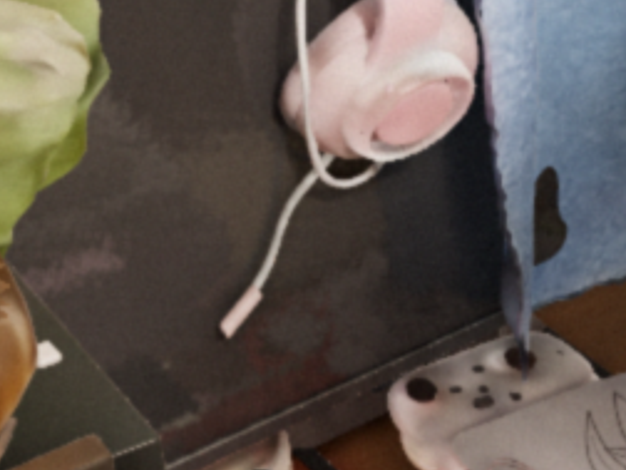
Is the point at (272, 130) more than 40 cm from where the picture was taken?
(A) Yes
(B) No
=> A
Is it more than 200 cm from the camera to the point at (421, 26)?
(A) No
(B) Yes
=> A
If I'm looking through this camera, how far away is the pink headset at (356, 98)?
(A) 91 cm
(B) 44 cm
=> A
